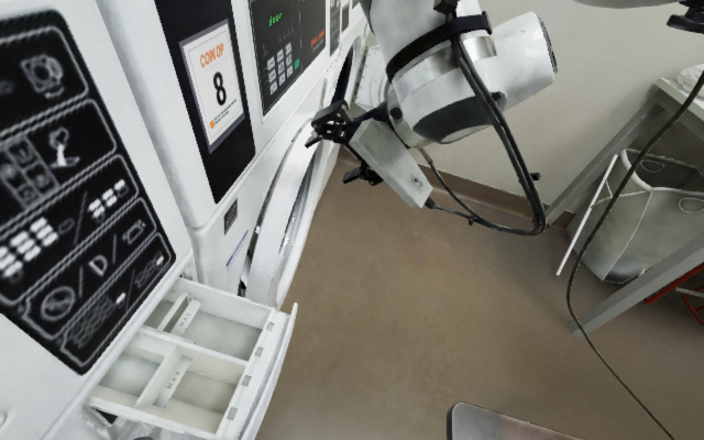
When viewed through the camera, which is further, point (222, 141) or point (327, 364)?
point (327, 364)

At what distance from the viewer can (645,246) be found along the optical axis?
1.56 meters

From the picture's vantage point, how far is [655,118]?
1.51 metres

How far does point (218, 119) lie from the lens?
327 millimetres

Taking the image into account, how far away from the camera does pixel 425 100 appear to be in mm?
289

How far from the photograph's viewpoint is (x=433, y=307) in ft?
4.70

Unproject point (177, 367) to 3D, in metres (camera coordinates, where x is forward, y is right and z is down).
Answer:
(0.292, -0.155, 0.132)

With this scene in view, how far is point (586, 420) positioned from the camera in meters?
1.24

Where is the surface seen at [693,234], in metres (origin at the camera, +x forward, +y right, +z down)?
(1.420, 1.481, 0.064)

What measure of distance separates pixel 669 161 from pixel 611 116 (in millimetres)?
388

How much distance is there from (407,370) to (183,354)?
3.504 ft

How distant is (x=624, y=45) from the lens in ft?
4.61

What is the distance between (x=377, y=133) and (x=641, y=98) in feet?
5.92

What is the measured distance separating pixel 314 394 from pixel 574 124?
1.74m

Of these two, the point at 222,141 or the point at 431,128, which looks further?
the point at 222,141

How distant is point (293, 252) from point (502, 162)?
1.43 m

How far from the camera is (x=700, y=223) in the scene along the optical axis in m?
1.38

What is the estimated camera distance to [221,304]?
34.3cm

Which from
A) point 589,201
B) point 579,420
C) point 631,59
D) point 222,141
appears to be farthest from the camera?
point 589,201

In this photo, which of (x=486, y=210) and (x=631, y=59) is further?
(x=486, y=210)

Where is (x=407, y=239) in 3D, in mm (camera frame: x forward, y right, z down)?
(1688, 286, 99)

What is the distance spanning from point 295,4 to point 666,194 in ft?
5.46

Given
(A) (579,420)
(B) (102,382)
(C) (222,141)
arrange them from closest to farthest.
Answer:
(B) (102,382) → (C) (222,141) → (A) (579,420)
